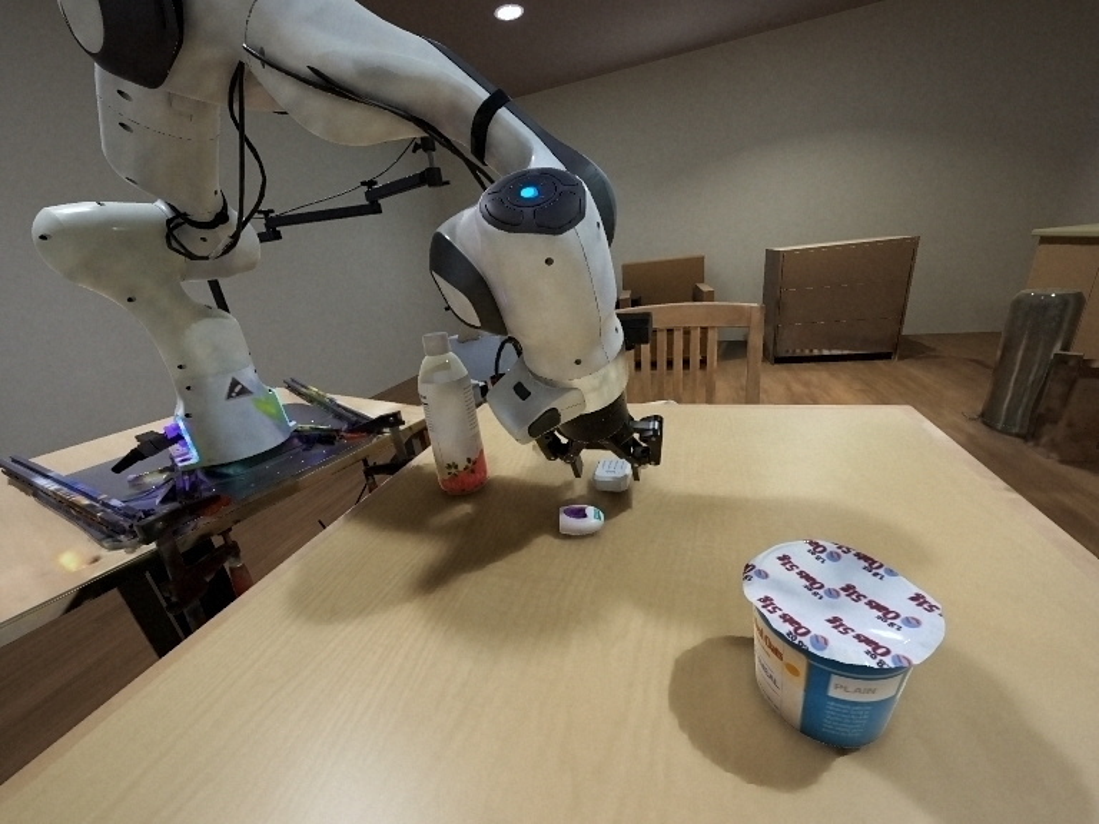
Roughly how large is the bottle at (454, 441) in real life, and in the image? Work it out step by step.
Physical size ~ 18.5 cm
Edges: (439, 354), (464, 494)
Apparent size = sqrt((464 - 439)**2 + (494 - 354)**2) = 142 px
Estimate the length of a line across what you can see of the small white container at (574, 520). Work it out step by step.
Physical size ~ 4.7 cm
Edges: (559, 520), (603, 520)
Apparent size = 603 - 559 = 44 px
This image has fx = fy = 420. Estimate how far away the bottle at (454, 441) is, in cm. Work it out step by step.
Depth = focal length * physical size / apparent size = 420 * 18.5 / 142 = 54.7 cm
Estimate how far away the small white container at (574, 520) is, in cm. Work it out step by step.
Depth = focal length * physical size / apparent size = 420 * 4.7 / 44 = 44.9 cm
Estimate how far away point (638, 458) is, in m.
0.475
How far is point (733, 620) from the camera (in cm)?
33.4
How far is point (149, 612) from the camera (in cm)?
106.5
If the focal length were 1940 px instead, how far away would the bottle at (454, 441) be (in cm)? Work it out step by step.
Depth = focal length * physical size / apparent size = 1940 * 18.5 / 142 = 252.7 cm
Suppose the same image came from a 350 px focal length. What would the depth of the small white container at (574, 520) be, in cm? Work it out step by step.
Depth = focal length * physical size / apparent size = 350 * 4.7 / 44 = 37.4 cm
